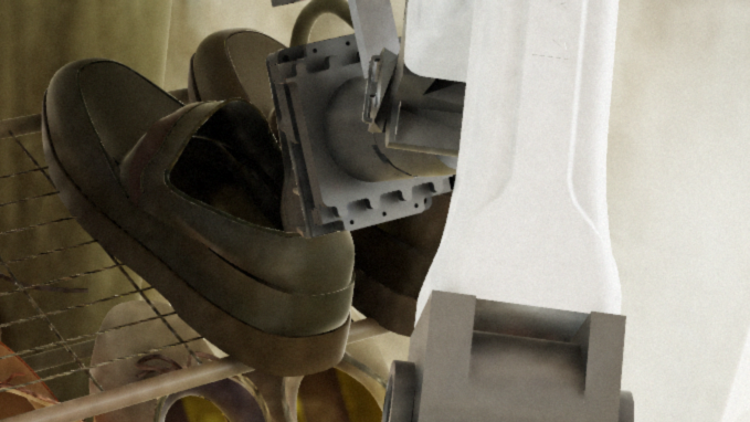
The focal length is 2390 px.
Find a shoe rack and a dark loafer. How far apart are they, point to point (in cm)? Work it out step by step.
Shoe rack: pixel (31, 124), depth ≈ 159.4 cm
Dark loafer: pixel (175, 170), depth ≈ 152.6 cm
Difference in the image plane ≈ 10.5 cm
Depth difference = 159.4 - 152.6 = 6.8 cm
Distance = √(difference in the image plane² + depth difference²) = √(10.5² + 6.8²) = 12.5 cm
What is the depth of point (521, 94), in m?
0.822
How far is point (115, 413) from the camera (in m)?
1.589
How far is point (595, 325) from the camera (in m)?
0.798
